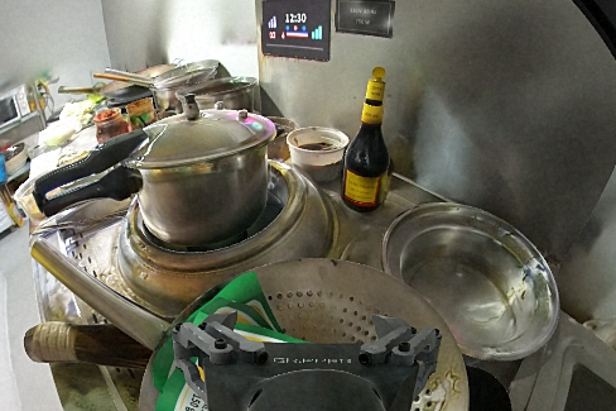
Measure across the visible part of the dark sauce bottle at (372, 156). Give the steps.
True size: about 8.5 cm
Opposite edges: (345, 152), (389, 160)
Size in pixels = sqrt((389 - 345)^2 + (160 - 152)^2) = 45 px
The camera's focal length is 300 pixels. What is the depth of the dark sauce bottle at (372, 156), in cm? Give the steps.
Depth = focal length * true size / size in pixels = 300 * 8.5 / 45 = 56.7 cm
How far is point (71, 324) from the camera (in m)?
0.30
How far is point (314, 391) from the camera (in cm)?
7.4
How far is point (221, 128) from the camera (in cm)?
40.5
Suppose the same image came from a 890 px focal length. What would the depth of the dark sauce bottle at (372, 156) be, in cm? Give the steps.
Depth = focal length * true size / size in pixels = 890 * 8.5 / 45 = 168.1 cm
